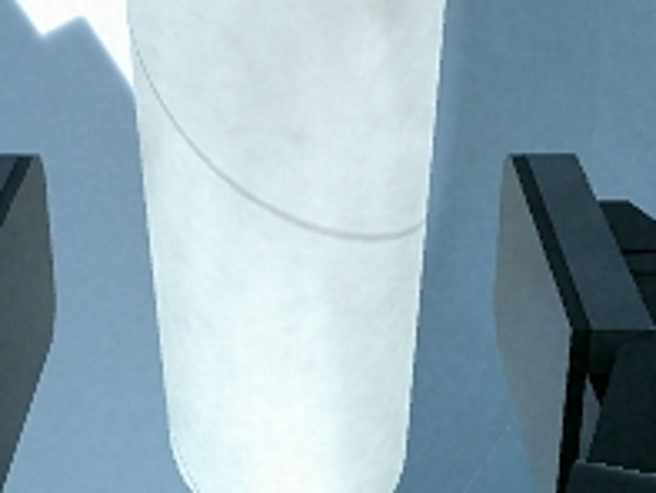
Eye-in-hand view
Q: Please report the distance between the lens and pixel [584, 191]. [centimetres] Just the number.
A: 13
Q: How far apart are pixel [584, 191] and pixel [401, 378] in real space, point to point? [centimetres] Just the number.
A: 8
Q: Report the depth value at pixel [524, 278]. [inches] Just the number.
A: 5
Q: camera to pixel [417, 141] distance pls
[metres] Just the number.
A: 0.17
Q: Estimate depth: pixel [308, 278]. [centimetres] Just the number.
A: 18
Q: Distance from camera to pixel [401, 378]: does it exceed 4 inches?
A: yep
